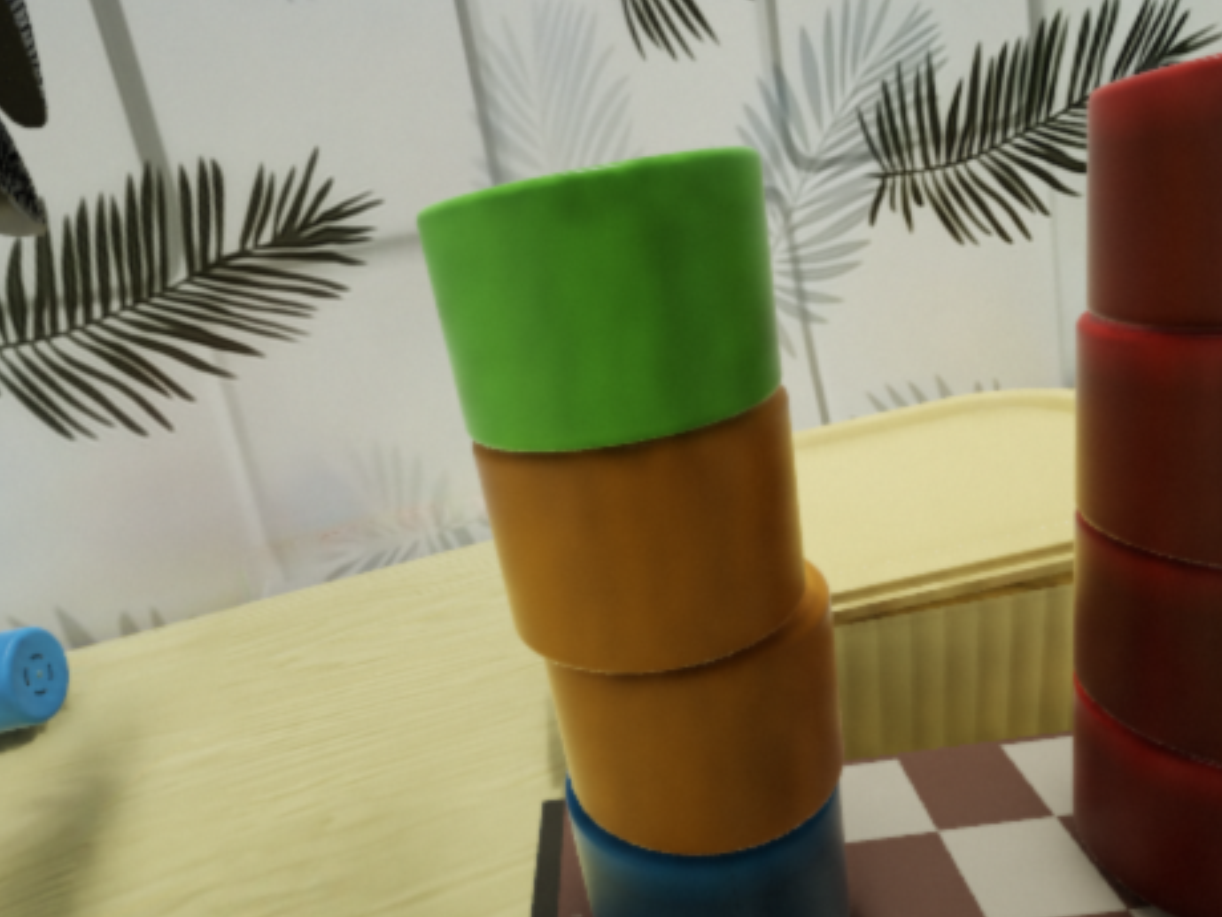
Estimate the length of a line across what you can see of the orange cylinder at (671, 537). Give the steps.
True size ≈ 4.9 cm
Edge pixels: (499, 569), (799, 514)
Size in pixels = sqrt((799 - 499)^2 + (569 - 514)^2) = 305 px
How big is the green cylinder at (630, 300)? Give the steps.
True size ≈ 4.9 cm
Edge pixels: (444, 334), (772, 275)
Size in pixels = sqrt((772 - 444)^2 + (334 - 275)^2) = 333 px
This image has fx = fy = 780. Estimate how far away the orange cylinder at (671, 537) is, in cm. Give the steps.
Depth = focal length * true size / size in pixels = 780 * 4.9 / 305 = 12.5 cm
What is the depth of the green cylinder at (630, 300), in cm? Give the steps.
Depth = focal length * true size / size in pixels = 780 * 4.9 / 333 = 11.5 cm
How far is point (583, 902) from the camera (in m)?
0.174
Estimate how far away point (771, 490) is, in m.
0.120
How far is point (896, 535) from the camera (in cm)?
26.1
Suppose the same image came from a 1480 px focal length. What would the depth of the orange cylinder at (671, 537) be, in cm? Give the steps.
Depth = focal length * true size / size in pixels = 1480 * 4.9 / 305 = 23.8 cm
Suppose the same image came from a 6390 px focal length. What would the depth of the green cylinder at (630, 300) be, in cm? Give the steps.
Depth = focal length * true size / size in pixels = 6390 * 4.9 / 333 = 94.0 cm
